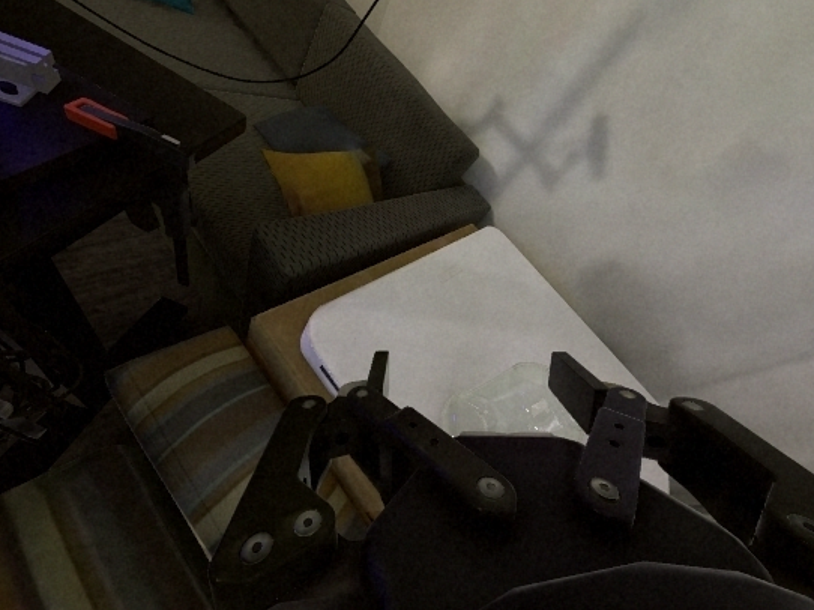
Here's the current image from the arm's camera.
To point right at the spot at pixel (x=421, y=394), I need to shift 1 inch left and 6 inches down.
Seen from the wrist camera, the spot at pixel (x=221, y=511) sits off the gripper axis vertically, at 7 inches down.
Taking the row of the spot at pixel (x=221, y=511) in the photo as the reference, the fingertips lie above it.
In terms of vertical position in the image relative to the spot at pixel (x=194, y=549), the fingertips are further up.
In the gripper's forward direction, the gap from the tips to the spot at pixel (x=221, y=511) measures 2 inches.
